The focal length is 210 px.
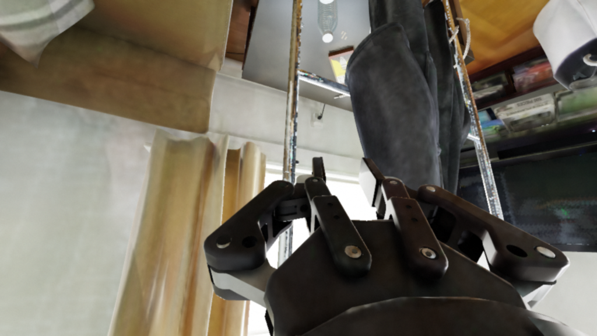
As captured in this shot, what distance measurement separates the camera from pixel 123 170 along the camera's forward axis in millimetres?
1125

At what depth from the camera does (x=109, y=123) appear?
1.162 m

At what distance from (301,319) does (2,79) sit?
1.322 metres

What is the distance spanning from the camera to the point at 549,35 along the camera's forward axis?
1114mm

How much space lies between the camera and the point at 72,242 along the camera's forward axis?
38.44 inches

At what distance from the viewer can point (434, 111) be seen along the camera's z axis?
0.279 m

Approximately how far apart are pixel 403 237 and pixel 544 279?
0.050 meters

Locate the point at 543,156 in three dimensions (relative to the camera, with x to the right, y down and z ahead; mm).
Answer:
(1597, -78, 1382)

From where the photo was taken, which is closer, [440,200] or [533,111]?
[440,200]

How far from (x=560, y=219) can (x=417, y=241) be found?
1.966 meters

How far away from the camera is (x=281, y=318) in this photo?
0.060m

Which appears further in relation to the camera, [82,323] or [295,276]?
[82,323]

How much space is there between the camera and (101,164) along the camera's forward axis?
109.9 cm

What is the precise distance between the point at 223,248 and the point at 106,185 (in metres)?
1.384

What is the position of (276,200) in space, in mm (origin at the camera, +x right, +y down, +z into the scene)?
(-11, 16, 107)

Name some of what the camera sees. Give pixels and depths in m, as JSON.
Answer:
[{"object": "water bottle", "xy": [327, 21], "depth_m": 0.609}, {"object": "clothes rack", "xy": [295, 74], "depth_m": 0.447}]

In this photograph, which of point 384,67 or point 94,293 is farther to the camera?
point 94,293

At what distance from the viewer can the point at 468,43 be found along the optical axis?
873mm
